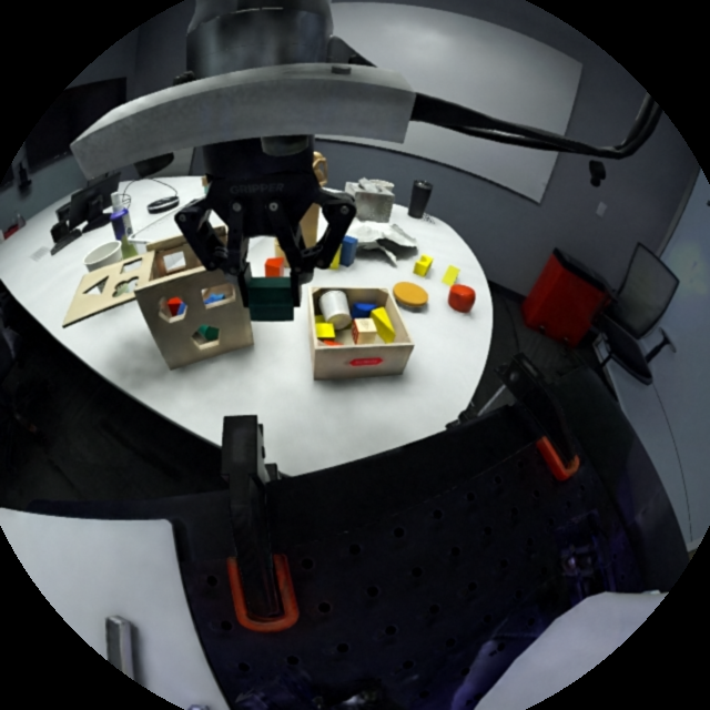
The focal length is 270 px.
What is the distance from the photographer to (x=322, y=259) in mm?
197

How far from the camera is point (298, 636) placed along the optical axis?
3.03 inches

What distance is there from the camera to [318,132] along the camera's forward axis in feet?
0.22

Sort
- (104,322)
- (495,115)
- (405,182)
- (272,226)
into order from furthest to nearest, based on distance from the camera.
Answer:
(405,182)
(495,115)
(104,322)
(272,226)

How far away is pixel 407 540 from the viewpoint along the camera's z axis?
0.392 ft

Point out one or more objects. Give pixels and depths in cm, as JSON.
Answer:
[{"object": "toy block", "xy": [362, 328], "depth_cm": 39.8}, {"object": "chair", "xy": [634, 362], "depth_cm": 96.7}, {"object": "small wooden box", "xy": [364, 361], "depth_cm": 35.4}, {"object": "wooden shape sorter", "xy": [185, 351], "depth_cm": 32.6}, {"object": "dark green block", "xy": [269, 305], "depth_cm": 22.3}]

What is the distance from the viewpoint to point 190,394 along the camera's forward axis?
12.43 inches

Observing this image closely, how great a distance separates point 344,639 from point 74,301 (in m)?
0.44

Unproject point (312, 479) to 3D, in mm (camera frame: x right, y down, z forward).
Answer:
(-24, 72, 143)

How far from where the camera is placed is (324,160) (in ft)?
1.32

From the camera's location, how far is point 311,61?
3.07 inches

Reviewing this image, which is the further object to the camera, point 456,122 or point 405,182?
point 405,182

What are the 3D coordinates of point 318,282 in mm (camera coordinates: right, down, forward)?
(-72, -144, 522)

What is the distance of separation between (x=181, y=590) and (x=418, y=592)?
12.2 cm

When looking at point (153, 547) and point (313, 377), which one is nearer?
point (153, 547)

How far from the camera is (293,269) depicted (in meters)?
0.20

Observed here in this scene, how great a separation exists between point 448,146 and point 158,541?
2.09 meters

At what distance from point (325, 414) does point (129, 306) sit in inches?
17.68
